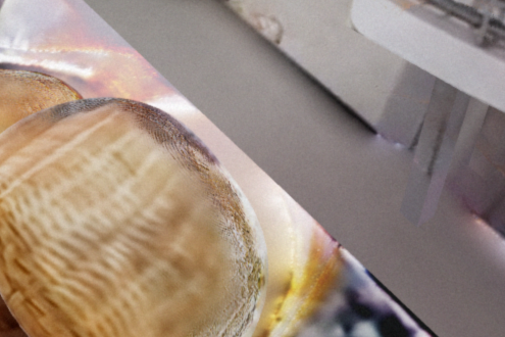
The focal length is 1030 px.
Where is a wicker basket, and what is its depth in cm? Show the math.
Pixel: (67, 213)
Opposite edges: (21, 328), (224, 166)
Span in pixels = sqrt((224 - 21)**2 + (328 - 166)**2) = 260 px
Real span ~ 14.1 cm
Depth = focal length * real span / span in pixels = 1030 * 14.1 / 260 = 55.9 cm
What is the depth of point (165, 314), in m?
0.52
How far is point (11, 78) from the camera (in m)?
0.63
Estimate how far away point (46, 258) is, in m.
0.51
